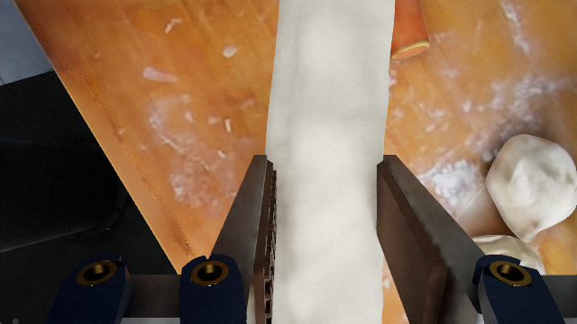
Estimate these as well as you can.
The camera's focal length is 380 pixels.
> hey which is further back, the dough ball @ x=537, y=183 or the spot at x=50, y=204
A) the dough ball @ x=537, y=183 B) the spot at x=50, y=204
B) the spot at x=50, y=204
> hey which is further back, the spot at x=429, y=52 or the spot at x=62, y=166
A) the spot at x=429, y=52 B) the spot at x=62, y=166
B) the spot at x=62, y=166
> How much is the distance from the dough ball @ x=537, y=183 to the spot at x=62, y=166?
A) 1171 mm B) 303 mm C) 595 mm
C) 595 mm
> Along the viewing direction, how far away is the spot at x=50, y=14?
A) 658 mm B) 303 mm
B) 303 mm
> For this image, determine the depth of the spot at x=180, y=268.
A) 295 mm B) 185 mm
A) 295 mm
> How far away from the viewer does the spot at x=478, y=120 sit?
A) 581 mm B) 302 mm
B) 302 mm
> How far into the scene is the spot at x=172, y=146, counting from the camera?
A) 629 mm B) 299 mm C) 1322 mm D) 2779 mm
B) 299 mm
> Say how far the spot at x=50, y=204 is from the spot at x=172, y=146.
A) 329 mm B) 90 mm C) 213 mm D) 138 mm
A) 329 mm
